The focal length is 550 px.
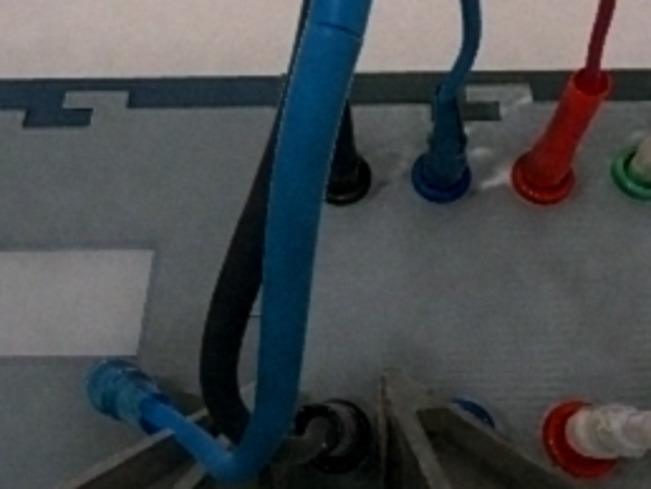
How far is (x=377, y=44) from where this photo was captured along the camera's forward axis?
0.846 feet

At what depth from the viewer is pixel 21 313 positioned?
0.399 ft

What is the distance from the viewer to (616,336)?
0.350 ft

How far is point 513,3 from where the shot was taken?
0.859ft

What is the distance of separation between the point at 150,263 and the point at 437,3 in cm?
20.8

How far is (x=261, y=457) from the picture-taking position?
42 millimetres

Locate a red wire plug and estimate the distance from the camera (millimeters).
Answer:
(556, 149), 108 millimeters

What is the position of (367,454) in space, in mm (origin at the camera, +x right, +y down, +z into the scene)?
(8, 39, 99)

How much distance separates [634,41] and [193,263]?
9.16 inches

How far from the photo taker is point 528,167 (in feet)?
0.387

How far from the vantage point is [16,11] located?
28.5cm

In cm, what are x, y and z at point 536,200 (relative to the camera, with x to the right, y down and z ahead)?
(4.8, -0.9, 11.9)

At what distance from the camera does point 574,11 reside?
0.257 meters

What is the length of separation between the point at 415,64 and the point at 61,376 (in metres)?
0.199

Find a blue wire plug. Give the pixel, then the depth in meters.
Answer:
[442, 167], 0.113 meters
